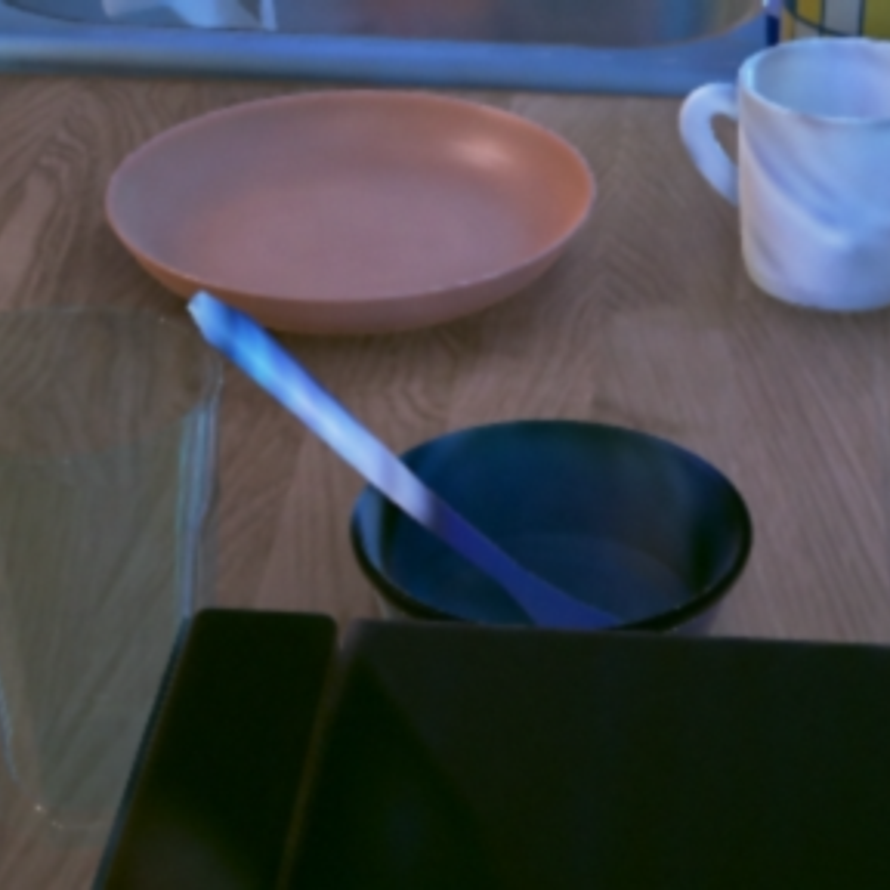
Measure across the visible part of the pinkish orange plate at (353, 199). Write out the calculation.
Actual span: about 19.1 cm
Opposite edges: (105, 211), (589, 211)
Span in the image = 589 - 105 = 484 px
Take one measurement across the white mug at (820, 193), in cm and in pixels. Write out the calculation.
Actual span: about 11.1 cm
Opposite edges: (820, 37), (820, 312)
Span in the image = 312 - 37 = 275 px
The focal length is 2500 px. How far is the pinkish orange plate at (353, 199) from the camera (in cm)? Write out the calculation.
Depth = focal length * actual span / span in the image = 2500 * 19.1 / 484 = 98.7 cm
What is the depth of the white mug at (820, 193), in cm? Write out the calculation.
Depth = focal length * actual span / span in the image = 2500 * 11.1 / 275 = 100.9 cm
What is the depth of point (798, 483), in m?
0.852
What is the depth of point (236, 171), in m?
1.054
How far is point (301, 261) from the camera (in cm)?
99.3
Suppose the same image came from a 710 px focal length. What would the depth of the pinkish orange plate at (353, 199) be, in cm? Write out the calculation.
Depth = focal length * actual span / span in the image = 710 * 19.1 / 484 = 28.0 cm
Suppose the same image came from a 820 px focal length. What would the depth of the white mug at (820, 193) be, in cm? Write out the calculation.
Depth = focal length * actual span / span in the image = 820 * 11.1 / 275 = 33.1 cm
